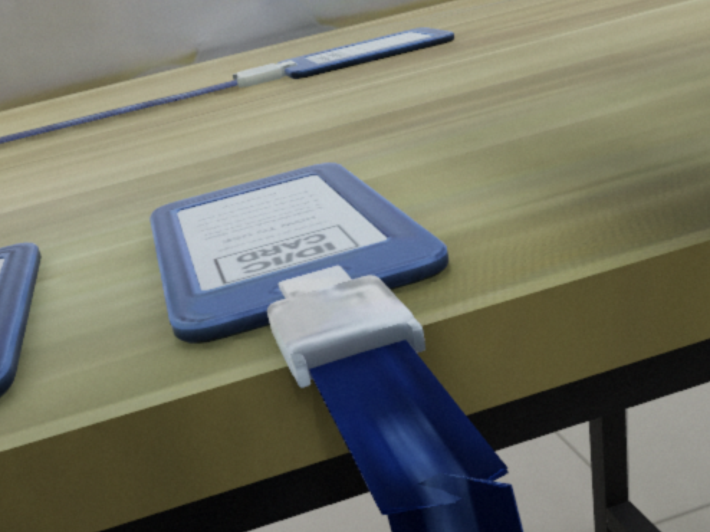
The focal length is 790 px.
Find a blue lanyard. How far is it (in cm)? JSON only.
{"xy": [226, 85], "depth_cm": 51.2}
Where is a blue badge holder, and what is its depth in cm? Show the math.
Position in the image: (236, 276)
Edges: (161, 280), (406, 215)
Apparent span = sqrt((406 - 161)^2 + (280 - 215)^2) = 253 px
Actual span ≈ 6.8 cm
Distance from the camera = focal length * actual span / apparent span = 790 * 6.8 / 253 = 21.2 cm
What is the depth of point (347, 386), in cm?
14.4
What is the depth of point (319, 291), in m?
0.17
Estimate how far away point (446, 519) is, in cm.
11.5
